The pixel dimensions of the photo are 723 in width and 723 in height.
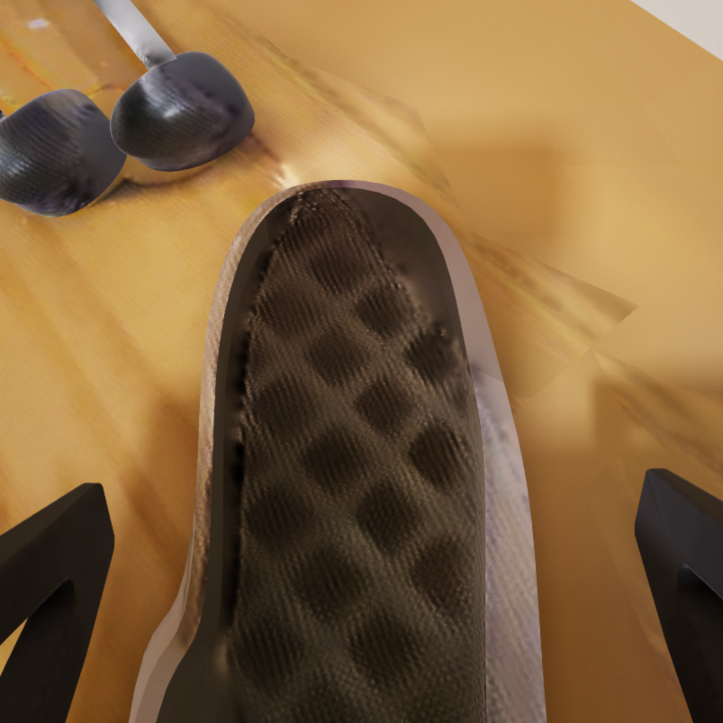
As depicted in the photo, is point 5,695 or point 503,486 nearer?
point 5,695

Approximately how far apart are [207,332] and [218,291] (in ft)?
0.03

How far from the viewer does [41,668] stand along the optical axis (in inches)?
3.87

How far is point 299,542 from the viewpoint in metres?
0.13

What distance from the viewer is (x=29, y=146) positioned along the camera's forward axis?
0.560 ft

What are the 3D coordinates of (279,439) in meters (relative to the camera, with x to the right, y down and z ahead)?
(-0.017, 0.016, 0.139)

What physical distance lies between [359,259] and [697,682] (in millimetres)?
102

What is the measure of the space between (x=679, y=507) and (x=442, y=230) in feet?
0.26

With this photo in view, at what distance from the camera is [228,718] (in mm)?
124

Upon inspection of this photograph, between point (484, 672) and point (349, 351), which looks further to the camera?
point (349, 351)

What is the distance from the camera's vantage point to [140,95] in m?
0.18

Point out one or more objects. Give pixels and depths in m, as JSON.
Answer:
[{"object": "shoe sole", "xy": [391, 489], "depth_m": 0.136}]

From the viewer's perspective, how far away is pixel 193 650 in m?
0.12

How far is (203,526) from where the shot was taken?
5.03 inches

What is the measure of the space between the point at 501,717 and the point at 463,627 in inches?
0.60

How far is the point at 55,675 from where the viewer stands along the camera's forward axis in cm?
9.9

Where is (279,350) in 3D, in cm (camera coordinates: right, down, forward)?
(-1.8, -0.3, 14.6)

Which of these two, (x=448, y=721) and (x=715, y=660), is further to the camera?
(x=448, y=721)
